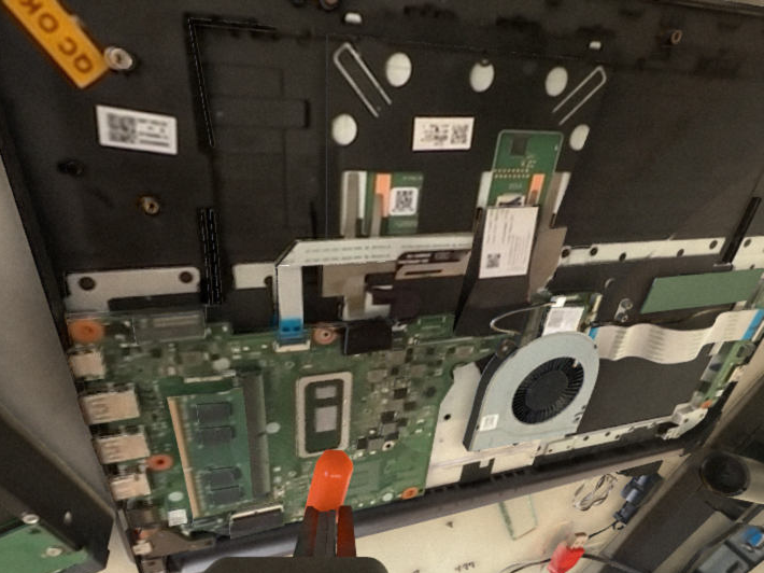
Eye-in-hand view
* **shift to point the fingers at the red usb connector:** 17.1 cm right and 15.6 cm down
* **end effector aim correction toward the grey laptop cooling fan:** 10.9 cm right and 0.6 cm up
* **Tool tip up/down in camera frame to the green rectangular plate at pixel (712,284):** up
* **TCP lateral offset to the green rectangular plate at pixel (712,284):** 20.1 cm right
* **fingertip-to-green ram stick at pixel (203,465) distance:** 6.9 cm
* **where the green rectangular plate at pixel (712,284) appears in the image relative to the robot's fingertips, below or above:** above
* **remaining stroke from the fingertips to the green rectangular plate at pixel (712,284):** 9.7 cm
